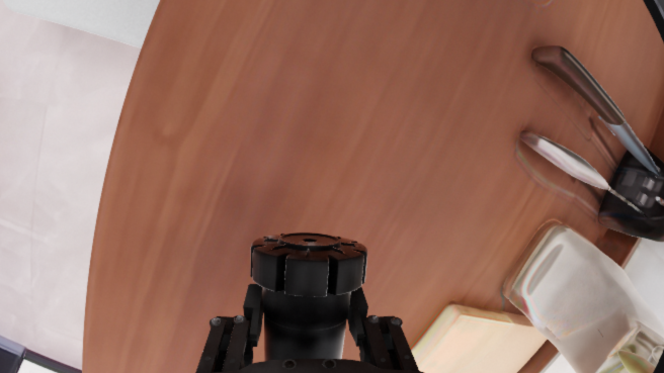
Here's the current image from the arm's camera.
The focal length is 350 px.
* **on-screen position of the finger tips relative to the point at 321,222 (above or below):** below
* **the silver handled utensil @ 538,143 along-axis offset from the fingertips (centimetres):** 9.4
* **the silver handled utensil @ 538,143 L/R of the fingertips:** right
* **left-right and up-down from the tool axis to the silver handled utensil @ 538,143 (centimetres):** right by 19.8, up by 6.7
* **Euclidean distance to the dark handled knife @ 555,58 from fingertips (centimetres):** 25.8
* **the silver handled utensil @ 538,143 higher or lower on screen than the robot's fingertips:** higher
